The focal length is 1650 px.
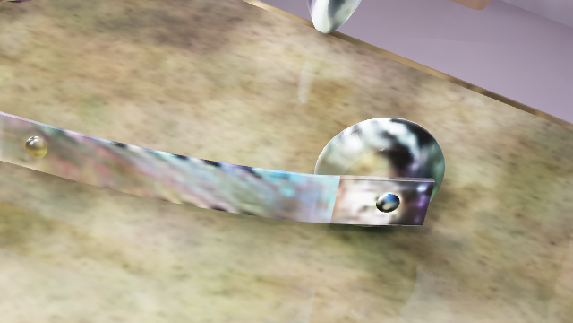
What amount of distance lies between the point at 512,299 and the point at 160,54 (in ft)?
0.47

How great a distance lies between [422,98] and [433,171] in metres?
0.08

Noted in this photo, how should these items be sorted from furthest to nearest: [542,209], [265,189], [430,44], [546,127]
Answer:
[430,44] → [546,127] → [542,209] → [265,189]

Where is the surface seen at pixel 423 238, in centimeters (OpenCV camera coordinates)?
(3.8, 2.1, 45.6)

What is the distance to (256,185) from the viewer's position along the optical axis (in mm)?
429

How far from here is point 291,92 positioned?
50.7 centimetres

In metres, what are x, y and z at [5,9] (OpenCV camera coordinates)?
(-0.089, -0.048, 0.520)

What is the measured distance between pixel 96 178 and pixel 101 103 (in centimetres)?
5.4

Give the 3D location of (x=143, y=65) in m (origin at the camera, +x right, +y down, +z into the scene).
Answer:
(-0.044, -0.029, 0.506)

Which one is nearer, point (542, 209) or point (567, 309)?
point (567, 309)

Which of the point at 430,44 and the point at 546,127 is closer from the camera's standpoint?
the point at 546,127

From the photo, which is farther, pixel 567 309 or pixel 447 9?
pixel 447 9

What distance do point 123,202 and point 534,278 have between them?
0.374ft

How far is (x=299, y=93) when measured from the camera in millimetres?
507

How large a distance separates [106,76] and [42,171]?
6.5 cm

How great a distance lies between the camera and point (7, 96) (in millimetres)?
480

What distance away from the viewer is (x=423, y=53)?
1.82 m

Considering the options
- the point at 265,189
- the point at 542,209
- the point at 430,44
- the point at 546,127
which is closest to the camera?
the point at 265,189

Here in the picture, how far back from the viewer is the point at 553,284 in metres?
0.45

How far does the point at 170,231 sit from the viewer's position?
1.442 feet

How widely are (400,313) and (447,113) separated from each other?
0.337 feet

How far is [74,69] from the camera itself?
498 millimetres

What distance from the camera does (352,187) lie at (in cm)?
43.0
